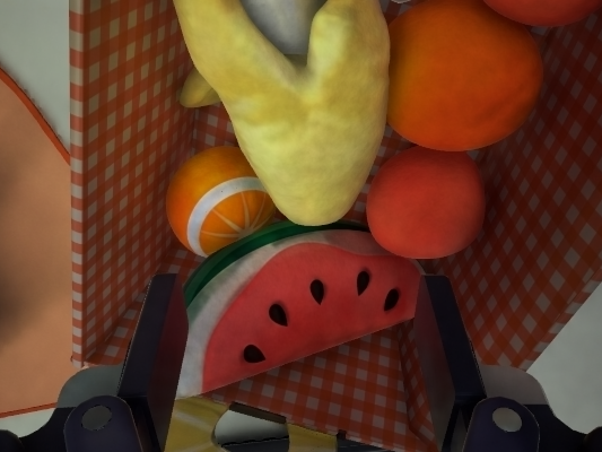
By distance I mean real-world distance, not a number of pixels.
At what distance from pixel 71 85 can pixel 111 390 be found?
9.7 centimetres

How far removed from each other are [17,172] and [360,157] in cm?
20.8

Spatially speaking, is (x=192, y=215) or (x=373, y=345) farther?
(x=373, y=345)

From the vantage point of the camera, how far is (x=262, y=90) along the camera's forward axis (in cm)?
18.8

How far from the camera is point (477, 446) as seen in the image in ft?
0.318

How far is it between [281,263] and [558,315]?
0.357ft

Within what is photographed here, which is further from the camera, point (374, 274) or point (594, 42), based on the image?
point (374, 274)

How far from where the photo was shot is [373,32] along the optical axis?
0.186 metres

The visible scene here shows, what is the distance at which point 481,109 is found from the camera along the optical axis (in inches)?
7.80

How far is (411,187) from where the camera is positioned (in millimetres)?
231

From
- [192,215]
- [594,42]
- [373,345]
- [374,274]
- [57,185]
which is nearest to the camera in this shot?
[594,42]

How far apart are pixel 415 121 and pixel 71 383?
149 millimetres

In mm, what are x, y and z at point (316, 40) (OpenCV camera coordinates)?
(5, -60, 179)

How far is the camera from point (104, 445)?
3.81 inches

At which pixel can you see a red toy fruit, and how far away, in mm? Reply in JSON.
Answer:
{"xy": [410, 206], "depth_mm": 229}

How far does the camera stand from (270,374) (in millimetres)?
264

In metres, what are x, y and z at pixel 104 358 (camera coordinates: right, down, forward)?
(-0.089, 0.060, 0.253)

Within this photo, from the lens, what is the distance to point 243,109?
0.196 m
